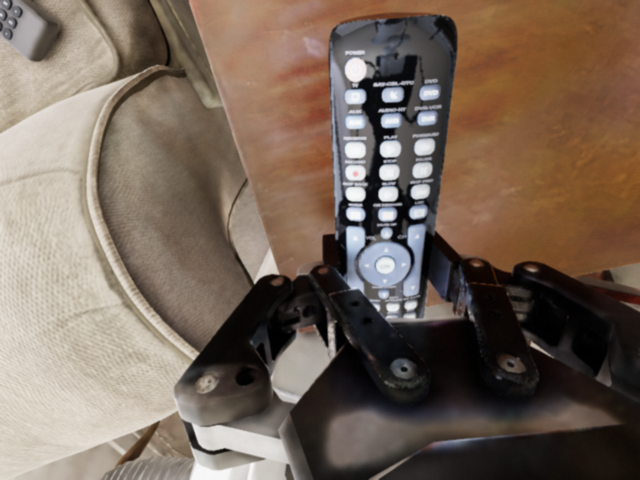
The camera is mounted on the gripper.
The distance of the black remote at 385,121 from point 27,194 is about 236 mm.
The distance between the lens and the black remote at 385,121 is 121 mm.
The Euclidean distance from point 248,93 to point 112,128 measures 122 mm.
Along the camera's viewing axis, point 112,128 is 265 mm out.
